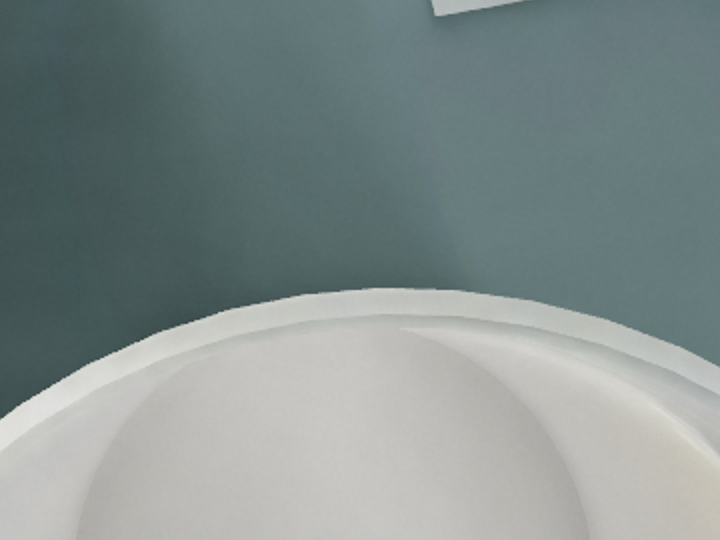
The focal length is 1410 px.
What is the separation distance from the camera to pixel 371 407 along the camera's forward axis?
0.206 metres

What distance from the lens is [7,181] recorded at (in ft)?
0.685

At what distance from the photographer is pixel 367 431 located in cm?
20.6

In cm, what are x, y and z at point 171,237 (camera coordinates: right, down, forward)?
(-2.8, -0.5, 21.0)

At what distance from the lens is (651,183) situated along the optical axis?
0.214m

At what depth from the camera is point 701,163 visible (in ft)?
0.705

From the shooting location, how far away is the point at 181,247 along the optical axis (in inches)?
8.28

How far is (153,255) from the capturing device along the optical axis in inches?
8.27

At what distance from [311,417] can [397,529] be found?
0.020m

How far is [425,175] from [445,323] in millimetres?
122

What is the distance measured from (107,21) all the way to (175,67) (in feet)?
0.041

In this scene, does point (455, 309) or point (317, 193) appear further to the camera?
point (317, 193)

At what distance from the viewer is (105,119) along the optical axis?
210 millimetres

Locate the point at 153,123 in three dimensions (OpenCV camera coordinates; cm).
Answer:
(-3.1, -2.2, 21.0)

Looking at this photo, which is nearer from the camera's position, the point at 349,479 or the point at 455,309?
the point at 455,309

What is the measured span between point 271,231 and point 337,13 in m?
0.034

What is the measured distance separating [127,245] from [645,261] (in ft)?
0.254

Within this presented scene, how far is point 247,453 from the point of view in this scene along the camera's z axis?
205mm

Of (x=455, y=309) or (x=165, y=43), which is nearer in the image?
(x=455, y=309)

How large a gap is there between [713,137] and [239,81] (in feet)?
0.235

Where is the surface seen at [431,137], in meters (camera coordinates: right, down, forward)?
(0.011, -0.020, 0.213)
